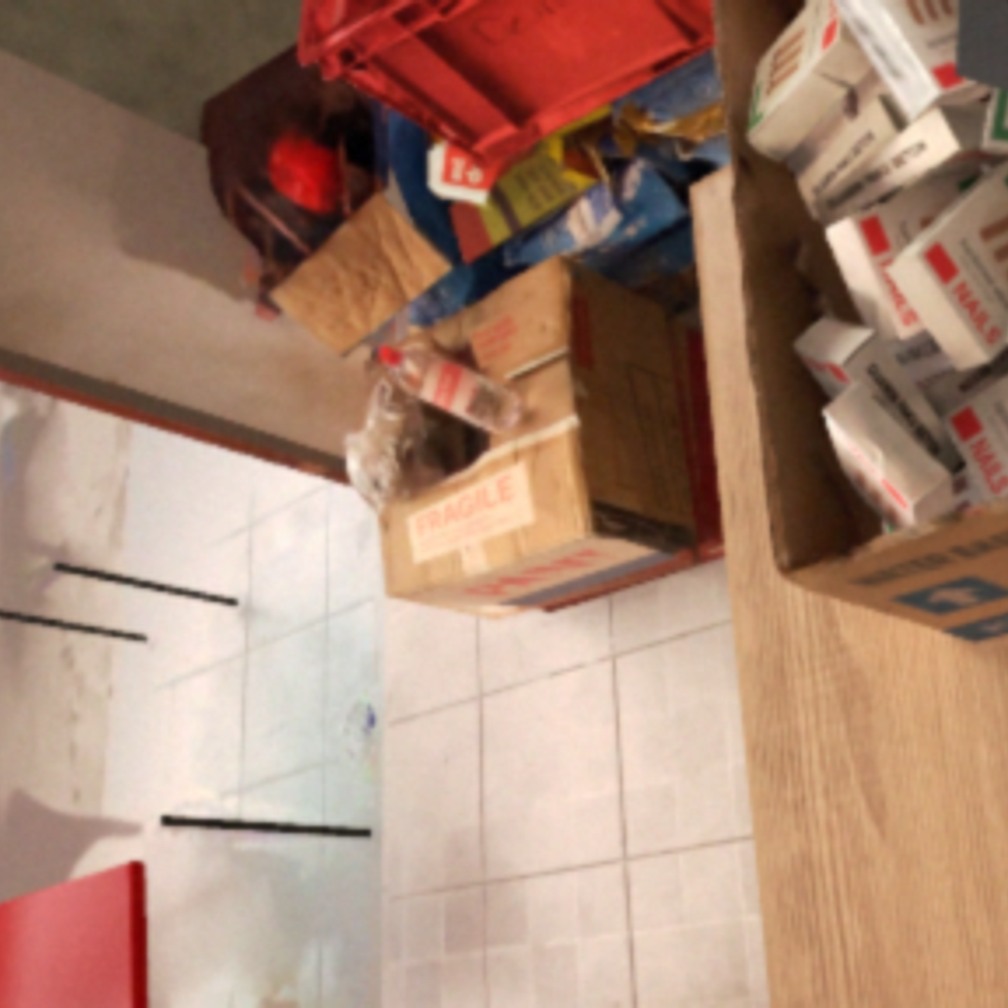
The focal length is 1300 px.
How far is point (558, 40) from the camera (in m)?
1.518
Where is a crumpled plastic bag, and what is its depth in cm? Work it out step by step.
Pixel: (362, 456)
Opposite edges: (370, 506), (377, 385)
Size in pixels = √((377 - 370)² + (506 - 385)²) = 121 px
Actual size ≈ 19.0 cm
Depth = focal length × actual size / size in pixels = 1300 × 19.0 / 121 = 204.1 cm
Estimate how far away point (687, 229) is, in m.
1.995
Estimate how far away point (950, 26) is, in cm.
66.8
